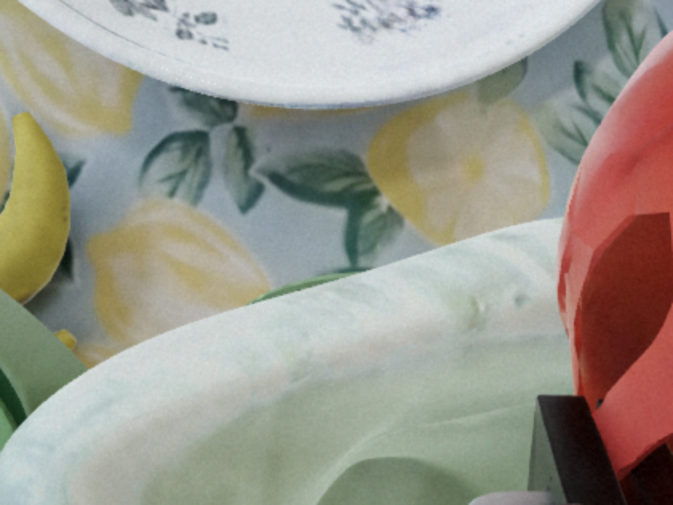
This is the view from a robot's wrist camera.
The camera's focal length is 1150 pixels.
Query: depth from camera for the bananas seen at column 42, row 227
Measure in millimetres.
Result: It's roughly 445 mm from the lens.
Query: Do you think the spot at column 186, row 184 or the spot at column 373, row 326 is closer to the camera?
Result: the spot at column 373, row 326
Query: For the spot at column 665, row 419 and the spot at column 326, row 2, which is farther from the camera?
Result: The more distant is the spot at column 326, row 2.
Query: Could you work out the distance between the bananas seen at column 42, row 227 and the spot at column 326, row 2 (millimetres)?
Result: It comes to 150 mm.
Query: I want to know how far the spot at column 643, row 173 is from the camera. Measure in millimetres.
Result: Maybe 154 mm.
